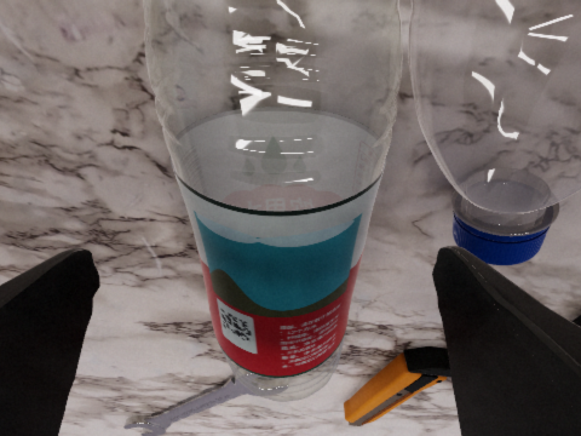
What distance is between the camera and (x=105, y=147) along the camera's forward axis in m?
0.137

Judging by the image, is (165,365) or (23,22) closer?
(23,22)

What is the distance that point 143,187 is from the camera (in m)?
0.151

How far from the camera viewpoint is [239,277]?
0.098 meters

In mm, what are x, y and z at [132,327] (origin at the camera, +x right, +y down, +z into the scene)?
(-112, 78, 233)

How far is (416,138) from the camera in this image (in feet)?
0.430

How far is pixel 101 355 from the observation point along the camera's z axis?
26.2cm

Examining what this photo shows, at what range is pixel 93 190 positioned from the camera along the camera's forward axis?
6.02 inches

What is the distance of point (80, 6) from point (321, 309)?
0.411ft

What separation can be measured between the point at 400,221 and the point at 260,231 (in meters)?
0.101

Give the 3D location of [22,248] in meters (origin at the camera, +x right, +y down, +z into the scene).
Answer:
(-0.147, 0.017, 0.181)

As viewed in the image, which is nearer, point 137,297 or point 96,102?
point 96,102

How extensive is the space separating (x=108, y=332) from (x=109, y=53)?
0.200 m

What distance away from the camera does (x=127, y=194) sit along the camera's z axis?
0.154 meters

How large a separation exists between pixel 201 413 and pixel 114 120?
0.329 m

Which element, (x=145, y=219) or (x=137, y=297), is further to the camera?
(x=137, y=297)

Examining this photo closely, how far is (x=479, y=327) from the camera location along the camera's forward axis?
0.066m
